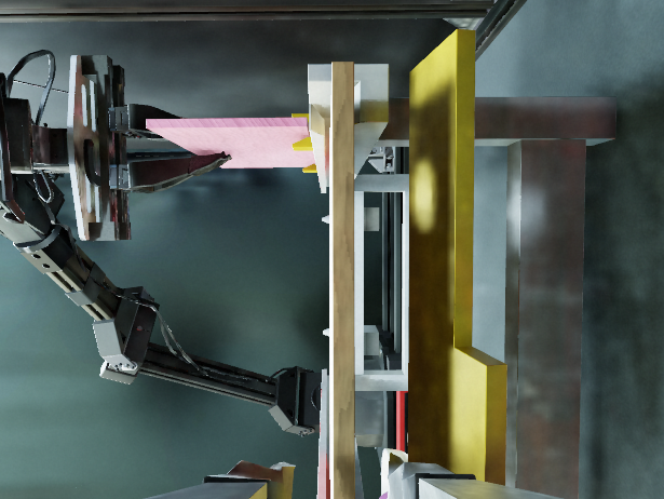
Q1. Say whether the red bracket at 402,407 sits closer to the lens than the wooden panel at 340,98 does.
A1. No

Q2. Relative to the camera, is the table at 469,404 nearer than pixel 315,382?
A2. Yes

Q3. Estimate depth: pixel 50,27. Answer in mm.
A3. 388 mm

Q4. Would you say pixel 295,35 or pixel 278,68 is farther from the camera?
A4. Pixel 278,68

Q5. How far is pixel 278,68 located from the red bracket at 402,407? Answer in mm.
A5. 423 mm

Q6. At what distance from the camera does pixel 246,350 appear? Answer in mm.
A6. 1030 mm

